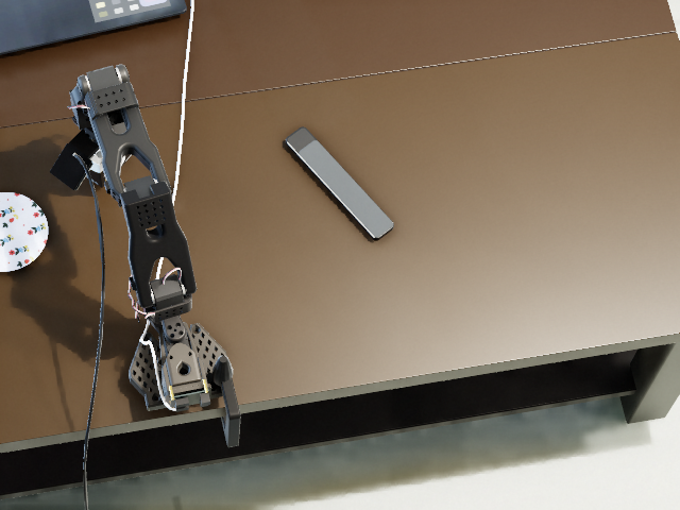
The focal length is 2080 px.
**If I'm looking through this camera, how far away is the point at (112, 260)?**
238 centimeters

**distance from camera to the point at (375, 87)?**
250 centimeters

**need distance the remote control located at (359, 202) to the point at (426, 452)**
46 centimeters

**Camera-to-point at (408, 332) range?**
237 centimeters

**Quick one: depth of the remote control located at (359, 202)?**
242 centimeters

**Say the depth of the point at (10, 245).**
238 centimeters

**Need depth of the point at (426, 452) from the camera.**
274 centimeters

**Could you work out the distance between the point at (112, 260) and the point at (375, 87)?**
38 centimeters

